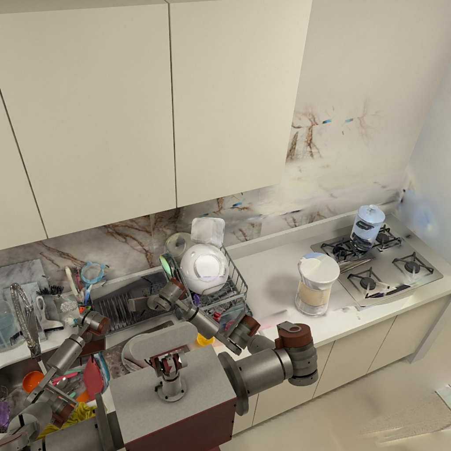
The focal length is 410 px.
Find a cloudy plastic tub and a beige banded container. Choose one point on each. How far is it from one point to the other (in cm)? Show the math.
Cloudy plastic tub: at (199, 229), depth ≈ 188.5 cm
Beige banded container: at (308, 292), depth ≈ 196.0 cm
Difference in the image plane ≈ 59.2 cm
Depth difference = 196.0 − 188.5 = 7.5 cm
Total distance = √(difference in the image plane² + depth difference²) = √(59.2² + 7.5²) = 59.7 cm
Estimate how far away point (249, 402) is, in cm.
216.8
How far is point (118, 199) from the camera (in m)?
1.399
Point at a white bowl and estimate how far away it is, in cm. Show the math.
Pixel: (208, 263)
Opposite edges: (193, 245), (213, 286)
Size in pixels = √((213 − 193)² + (286 − 245)²) = 46 px
Physical size ≈ 20.8 cm
Distance = focal length × physical size ÷ size in pixels = 410 × 20.8 ÷ 46 = 185.4 cm
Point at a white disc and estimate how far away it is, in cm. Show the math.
Pixel: (327, 271)
Opposite edges: (301, 256), (332, 283)
Size in pixels = √((332 − 301)² + (283 − 256)²) = 41 px
Physical size ≈ 19.3 cm
Distance = focal length × physical size ÷ size in pixels = 410 × 19.3 ÷ 41 = 193.0 cm
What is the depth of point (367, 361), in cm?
254.2
